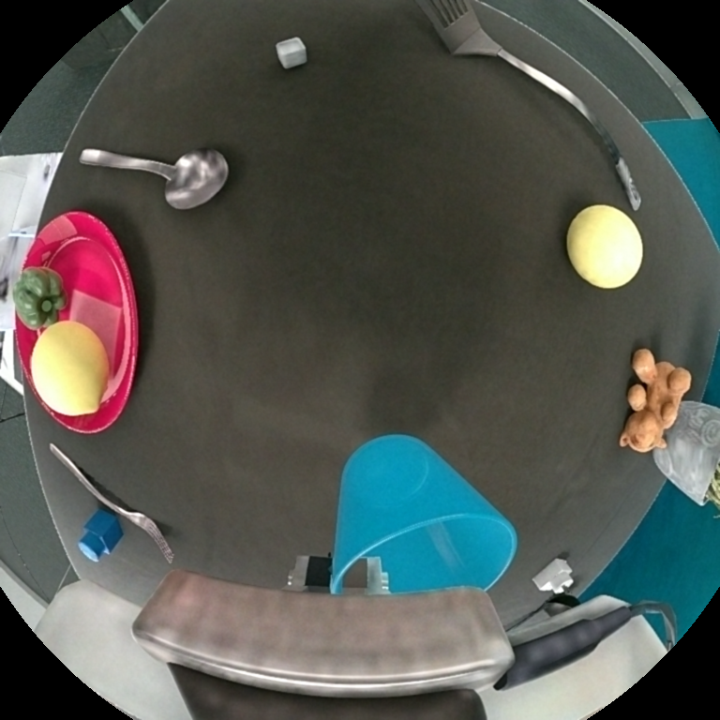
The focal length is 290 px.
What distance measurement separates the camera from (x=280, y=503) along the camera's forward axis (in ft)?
0.723

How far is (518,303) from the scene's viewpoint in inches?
7.78

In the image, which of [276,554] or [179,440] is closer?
[179,440]

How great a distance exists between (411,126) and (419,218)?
75 millimetres

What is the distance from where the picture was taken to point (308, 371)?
19.7 cm

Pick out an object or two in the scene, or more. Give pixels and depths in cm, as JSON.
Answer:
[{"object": "green bell pepper", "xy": [49, 295], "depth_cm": 13.3}, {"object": "yellow lemon", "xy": [72, 372], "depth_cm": 12.6}, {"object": "silver spoon", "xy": [188, 182], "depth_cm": 15.6}, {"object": "orange toy bear", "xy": [667, 382], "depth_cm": 18.5}, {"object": "silver fork", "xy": [147, 522], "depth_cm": 21.6}]

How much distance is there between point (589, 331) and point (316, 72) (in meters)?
0.315

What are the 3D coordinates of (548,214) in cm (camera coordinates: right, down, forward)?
(15.3, -11.8, 18.3)

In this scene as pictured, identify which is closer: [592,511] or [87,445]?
[87,445]

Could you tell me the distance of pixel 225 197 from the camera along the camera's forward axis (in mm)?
164

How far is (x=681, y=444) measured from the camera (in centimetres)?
20.1

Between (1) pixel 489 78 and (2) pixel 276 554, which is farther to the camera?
(2) pixel 276 554

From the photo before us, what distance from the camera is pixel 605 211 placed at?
136mm

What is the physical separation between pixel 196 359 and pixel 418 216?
18.4 cm

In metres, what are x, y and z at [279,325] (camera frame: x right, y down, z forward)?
(-0.053, -0.023, 0.188)

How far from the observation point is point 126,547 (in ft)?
0.748

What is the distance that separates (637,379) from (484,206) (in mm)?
272

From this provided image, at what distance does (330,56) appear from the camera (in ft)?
0.459
